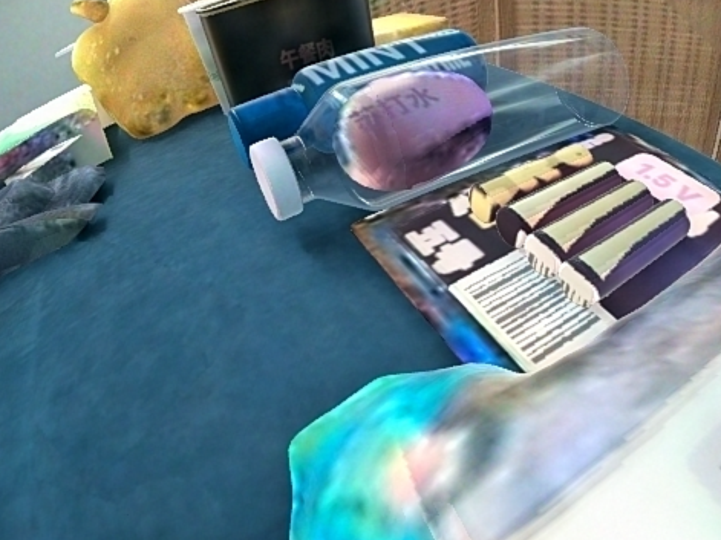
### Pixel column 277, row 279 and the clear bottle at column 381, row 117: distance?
It comes to 6.6 cm.

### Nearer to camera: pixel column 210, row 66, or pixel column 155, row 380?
Pixel column 155, row 380 is closest.

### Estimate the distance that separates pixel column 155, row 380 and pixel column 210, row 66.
I'd say 23.9 cm.

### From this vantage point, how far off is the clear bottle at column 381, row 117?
Depth: 15.3 cm.

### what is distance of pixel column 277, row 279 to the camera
About 16.8 cm.

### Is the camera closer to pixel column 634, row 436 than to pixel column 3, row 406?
yep

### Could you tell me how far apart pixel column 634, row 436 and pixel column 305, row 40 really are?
It comes to 25.7 cm.

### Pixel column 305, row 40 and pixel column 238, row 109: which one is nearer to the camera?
Pixel column 238, row 109 is nearer.

